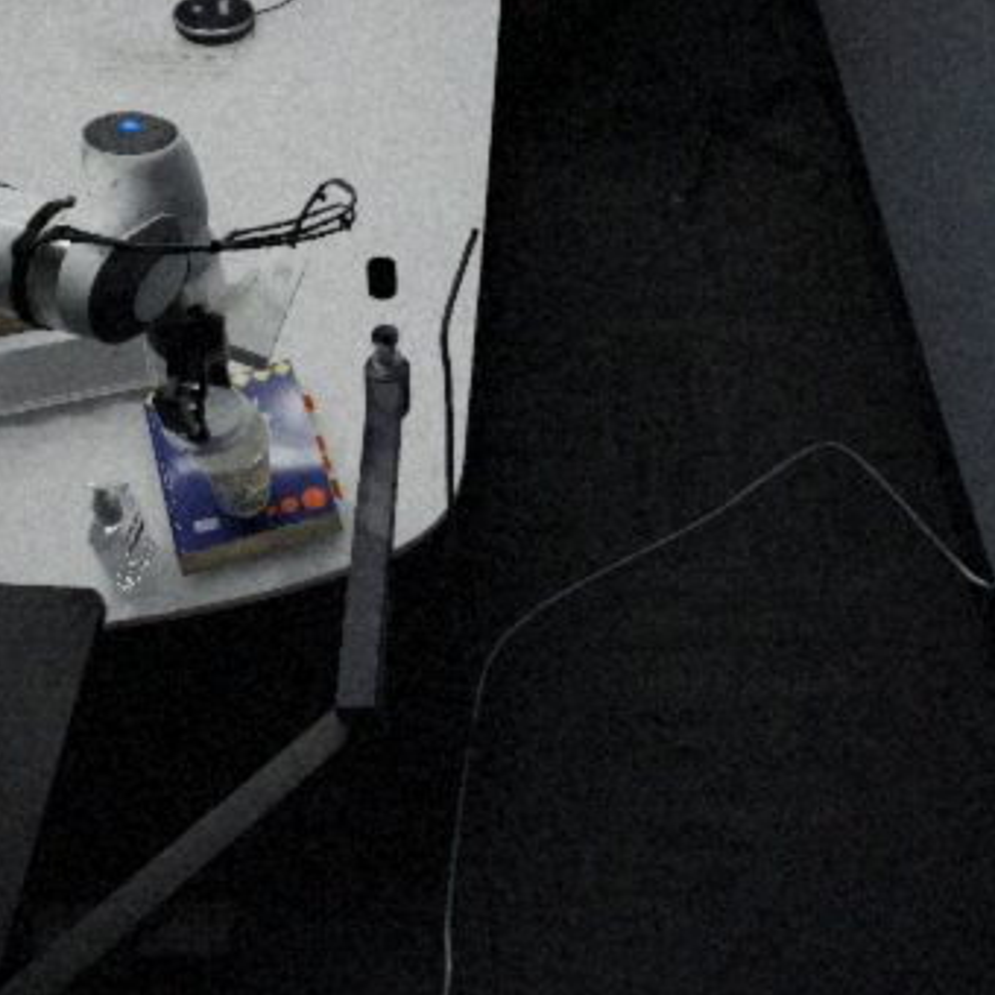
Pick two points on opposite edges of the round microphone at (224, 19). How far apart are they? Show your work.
Real size: about 13.6 cm
Endpoints: (173, 19), (254, 19)
Size in pixels = 254 - 173 = 81 px
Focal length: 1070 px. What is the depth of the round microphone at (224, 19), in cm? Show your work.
Depth = focal length * real size / size in pixels = 1070 * 13.6 / 81 = 179.7 cm
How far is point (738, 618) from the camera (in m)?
2.04
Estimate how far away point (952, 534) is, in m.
2.20
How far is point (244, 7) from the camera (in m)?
1.87
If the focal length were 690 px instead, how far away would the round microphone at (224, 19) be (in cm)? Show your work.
Depth = focal length * real size / size in pixels = 690 * 13.6 / 81 = 115.9 cm
